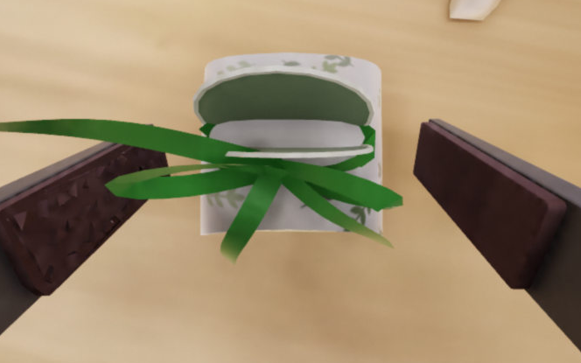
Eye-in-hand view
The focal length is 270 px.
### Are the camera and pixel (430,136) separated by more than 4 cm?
Yes.

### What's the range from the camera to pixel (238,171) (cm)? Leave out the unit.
7.1

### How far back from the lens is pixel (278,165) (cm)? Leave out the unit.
6.8

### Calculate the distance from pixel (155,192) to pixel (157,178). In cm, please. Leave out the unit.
0.4

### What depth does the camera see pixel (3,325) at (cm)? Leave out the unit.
5.0

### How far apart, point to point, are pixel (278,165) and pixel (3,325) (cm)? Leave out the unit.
5.7

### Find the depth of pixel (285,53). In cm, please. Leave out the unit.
8.1

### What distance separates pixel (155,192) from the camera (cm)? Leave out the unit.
6.9

